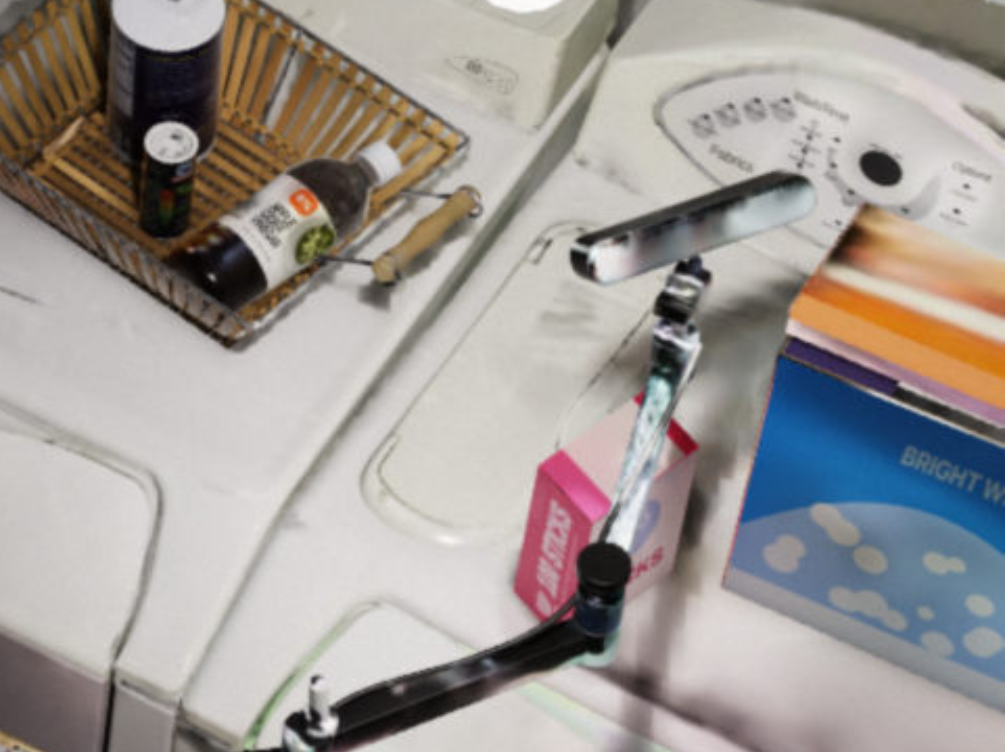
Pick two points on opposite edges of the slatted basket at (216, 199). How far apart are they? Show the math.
Physical size ≈ 24.2 cm
Edge pixels: (104, 263), (273, 7)
Size in pixels = √((273 − 104)² + (263 − 7)²) = 307 px
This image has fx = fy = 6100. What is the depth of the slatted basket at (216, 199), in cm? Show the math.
Depth = focal length × physical size ÷ size in pixels = 6100 × 24.2 ÷ 307 = 480.8 cm
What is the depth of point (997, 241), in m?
4.506
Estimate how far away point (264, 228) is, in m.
4.488
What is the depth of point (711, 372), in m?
4.515
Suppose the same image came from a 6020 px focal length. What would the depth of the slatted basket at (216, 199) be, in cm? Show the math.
Depth = focal length × physical size ÷ size in pixels = 6020 × 24.2 ÷ 307 = 474.5 cm
